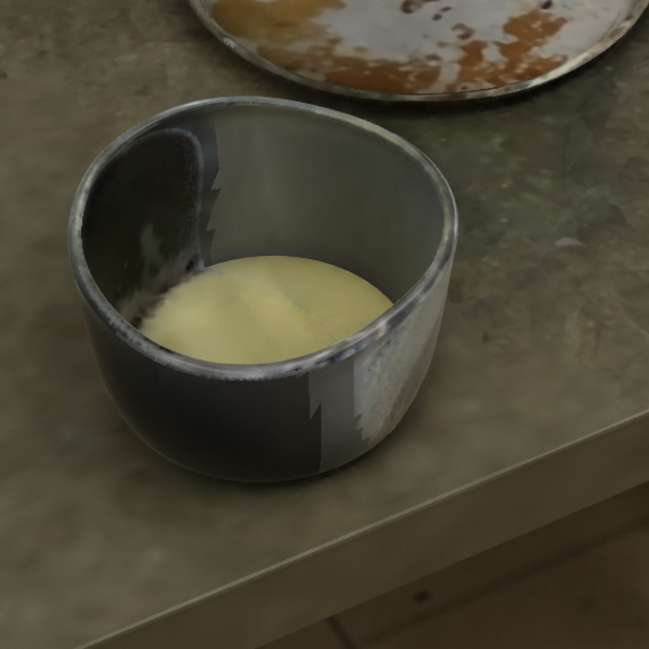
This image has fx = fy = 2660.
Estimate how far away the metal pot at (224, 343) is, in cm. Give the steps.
True size ≈ 23.5 cm
Edges: (214, 477), (288, 100)
Apparent size = sqrt((288 - 214)^2 + (477 - 100)^2) = 384 px
Depth = focal length * true size / apparent size = 2660 * 23.5 / 384 = 162.8 cm
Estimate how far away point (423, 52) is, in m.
1.795
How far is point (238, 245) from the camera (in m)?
1.655
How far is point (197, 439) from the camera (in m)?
1.499
